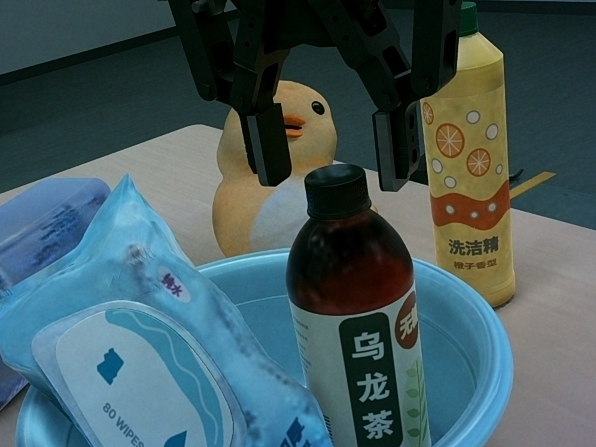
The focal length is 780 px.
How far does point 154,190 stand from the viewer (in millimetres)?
969

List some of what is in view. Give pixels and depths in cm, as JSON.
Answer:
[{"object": "light blue wet wipes pack", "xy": [173, 386], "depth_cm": 38.9}, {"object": "dark bottle", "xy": [370, 304], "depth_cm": 37.1}]

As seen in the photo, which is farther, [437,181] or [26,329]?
[437,181]

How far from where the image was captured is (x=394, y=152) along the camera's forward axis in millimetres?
347

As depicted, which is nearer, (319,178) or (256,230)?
(319,178)

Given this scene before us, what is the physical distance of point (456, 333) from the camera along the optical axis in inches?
17.75

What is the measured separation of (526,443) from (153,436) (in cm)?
22.4

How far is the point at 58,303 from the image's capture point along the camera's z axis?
0.400m

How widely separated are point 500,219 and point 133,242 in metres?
0.296

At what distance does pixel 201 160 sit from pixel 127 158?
12.6cm

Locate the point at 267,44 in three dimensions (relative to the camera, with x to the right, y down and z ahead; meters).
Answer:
(-0.014, -0.084, 0.368)

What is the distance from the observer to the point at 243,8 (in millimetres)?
342

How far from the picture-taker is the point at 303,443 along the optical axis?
39.5 cm

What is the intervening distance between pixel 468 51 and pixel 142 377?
0.307 m

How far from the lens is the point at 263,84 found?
0.378 meters

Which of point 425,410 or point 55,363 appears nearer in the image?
point 55,363

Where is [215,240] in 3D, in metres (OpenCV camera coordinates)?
(-0.084, 0.018, 0.803)

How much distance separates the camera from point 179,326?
1.296 feet
